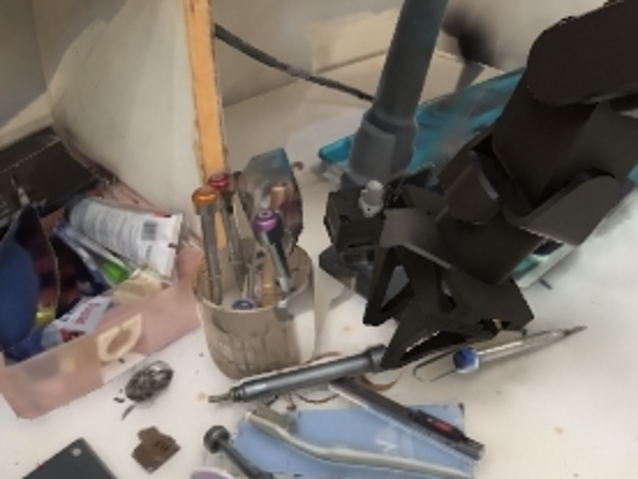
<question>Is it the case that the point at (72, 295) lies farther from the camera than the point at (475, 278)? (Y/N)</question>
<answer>Y</answer>
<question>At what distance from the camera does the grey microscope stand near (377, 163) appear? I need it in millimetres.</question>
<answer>about 451 mm</answer>
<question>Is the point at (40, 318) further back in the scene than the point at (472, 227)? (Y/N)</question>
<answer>Y</answer>
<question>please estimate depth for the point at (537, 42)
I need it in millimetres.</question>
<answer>about 300 mm</answer>
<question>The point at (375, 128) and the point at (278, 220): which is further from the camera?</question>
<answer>the point at (375, 128)</answer>
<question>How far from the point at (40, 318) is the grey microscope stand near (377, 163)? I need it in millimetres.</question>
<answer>about 267 mm</answer>
